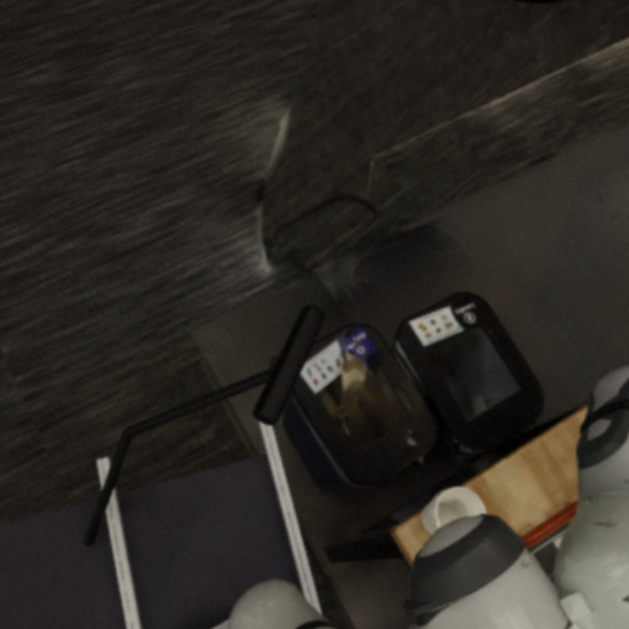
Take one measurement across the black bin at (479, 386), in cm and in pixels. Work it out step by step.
Actual size ≈ 39.2 cm
Edges: (429, 304), (510, 437)
Size in pixels = √((510 - 429)² + (437 - 304)²) = 156 px
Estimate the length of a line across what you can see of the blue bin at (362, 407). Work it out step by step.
Actual size ≈ 37.6 cm
Edges: (321, 338), (399, 469)
Size in pixels = √((399 - 321)² + (469 - 338)²) = 152 px
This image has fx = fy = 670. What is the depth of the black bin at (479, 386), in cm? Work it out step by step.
Depth = focal length · actual size / size in pixels = 670 · 39.2 / 156 = 168.4 cm
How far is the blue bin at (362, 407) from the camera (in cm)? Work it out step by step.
Depth = focal length · actual size / size in pixels = 670 · 37.6 / 152 = 165.7 cm
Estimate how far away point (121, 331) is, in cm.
219.6
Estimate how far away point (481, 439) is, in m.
1.648
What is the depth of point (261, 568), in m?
1.188
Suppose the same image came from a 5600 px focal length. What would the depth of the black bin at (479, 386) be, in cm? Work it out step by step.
Depth = focal length · actual size / size in pixels = 5600 · 39.2 / 156 = 1407.2 cm
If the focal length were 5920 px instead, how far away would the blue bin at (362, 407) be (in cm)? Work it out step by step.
Depth = focal length · actual size / size in pixels = 5920 · 37.6 / 152 = 1464.4 cm
